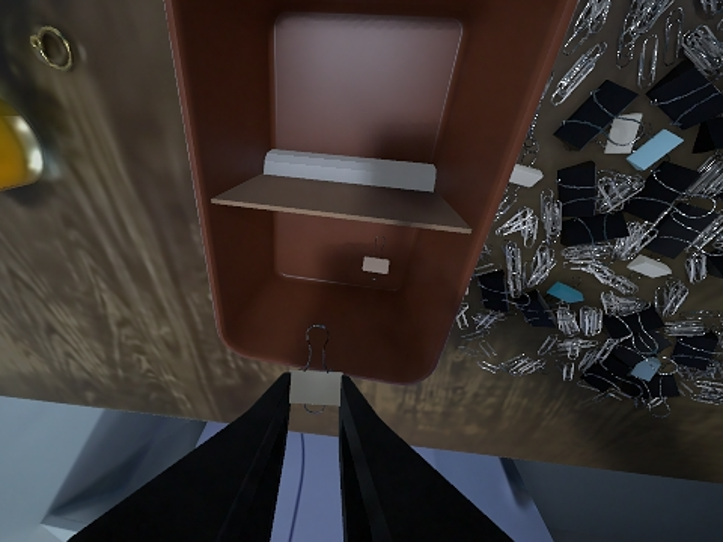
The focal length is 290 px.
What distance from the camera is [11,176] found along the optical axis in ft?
0.601

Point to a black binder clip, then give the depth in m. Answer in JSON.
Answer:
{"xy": [695, 345], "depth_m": 0.265}

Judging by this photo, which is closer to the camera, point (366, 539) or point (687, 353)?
point (366, 539)

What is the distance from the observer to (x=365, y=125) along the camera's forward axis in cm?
19.2

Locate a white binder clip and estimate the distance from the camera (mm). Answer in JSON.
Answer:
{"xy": [312, 393], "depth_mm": 105}

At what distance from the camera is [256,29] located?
0.151 m

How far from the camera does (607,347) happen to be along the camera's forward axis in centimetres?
27.0

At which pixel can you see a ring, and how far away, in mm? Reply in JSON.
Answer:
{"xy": [38, 45], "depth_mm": 165}

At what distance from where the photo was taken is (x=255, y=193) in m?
0.151

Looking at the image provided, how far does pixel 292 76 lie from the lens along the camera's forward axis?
6.98 inches

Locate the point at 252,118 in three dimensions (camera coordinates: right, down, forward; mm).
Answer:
(-67, -90, 163)

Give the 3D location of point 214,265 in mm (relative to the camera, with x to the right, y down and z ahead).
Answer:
(-83, -3, 150)

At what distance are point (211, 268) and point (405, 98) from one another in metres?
0.154

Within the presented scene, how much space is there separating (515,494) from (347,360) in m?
0.924

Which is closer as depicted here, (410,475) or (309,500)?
(410,475)

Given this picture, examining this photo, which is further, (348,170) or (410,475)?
(348,170)

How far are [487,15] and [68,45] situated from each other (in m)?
0.255

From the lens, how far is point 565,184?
0.681ft

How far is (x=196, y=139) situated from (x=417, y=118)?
0.133 meters

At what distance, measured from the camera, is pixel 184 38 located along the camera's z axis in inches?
4.00
